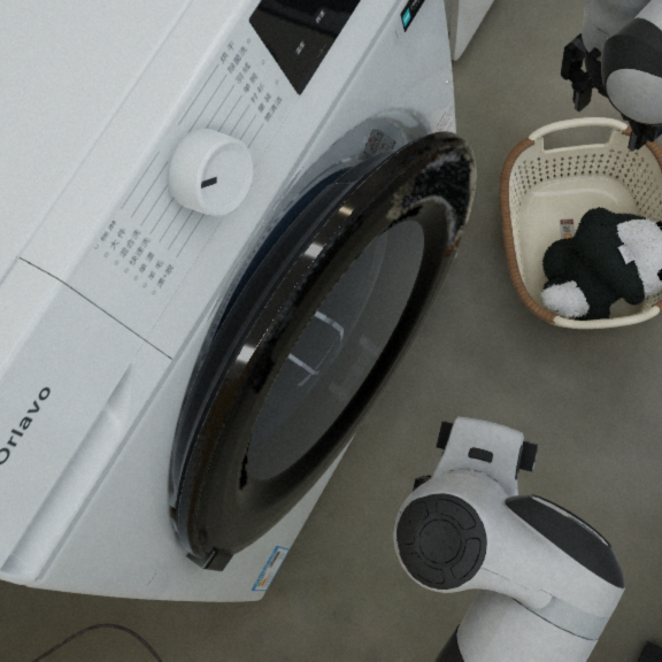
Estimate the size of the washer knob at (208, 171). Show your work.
True size ≈ 5.8 cm
Edge pixels: (169, 157), (250, 187)
Size in pixels = sqrt((250 - 169)^2 + (187 - 157)^2) = 86 px
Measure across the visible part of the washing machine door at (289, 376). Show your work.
True size ≈ 41.6 cm
Edge pixels: (182, 544), (448, 131)
Size in pixels = sqrt((448 - 182)^2 + (544 - 131)^2) = 491 px
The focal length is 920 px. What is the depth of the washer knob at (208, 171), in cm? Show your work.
Depth = focal length * true size / size in pixels = 920 * 5.8 / 86 = 62.0 cm
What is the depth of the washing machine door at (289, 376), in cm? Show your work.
Depth = focal length * true size / size in pixels = 920 * 41.6 / 491 = 77.9 cm
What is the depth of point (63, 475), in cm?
62.3
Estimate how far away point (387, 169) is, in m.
0.724
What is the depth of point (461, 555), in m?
0.663
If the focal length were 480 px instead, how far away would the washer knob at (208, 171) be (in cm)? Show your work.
Depth = focal length * true size / size in pixels = 480 * 5.8 / 86 = 32.4 cm
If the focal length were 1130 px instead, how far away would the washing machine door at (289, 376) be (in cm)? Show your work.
Depth = focal length * true size / size in pixels = 1130 * 41.6 / 491 = 95.7 cm
